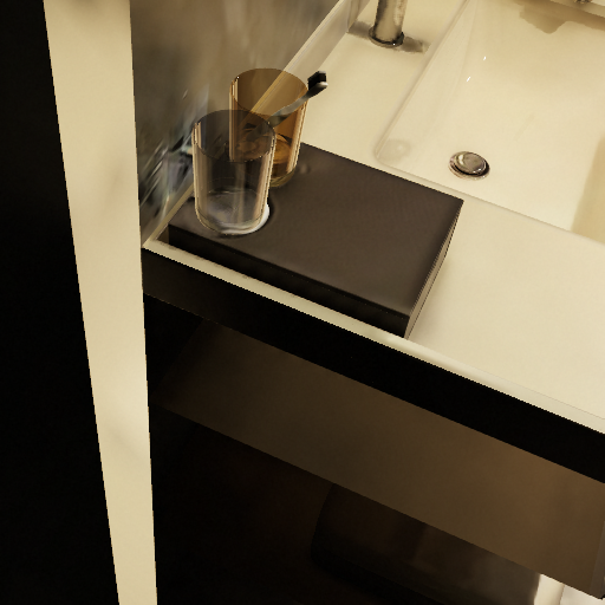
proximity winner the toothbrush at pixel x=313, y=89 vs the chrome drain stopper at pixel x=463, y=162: the toothbrush
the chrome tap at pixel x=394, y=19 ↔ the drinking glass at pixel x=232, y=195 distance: 54 centimetres
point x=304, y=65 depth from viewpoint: 114 centimetres
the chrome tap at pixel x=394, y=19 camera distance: 123 centimetres
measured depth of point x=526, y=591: 110 centimetres
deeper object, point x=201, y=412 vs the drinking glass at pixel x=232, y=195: point x=201, y=412
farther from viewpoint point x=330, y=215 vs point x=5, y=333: point x=330, y=215
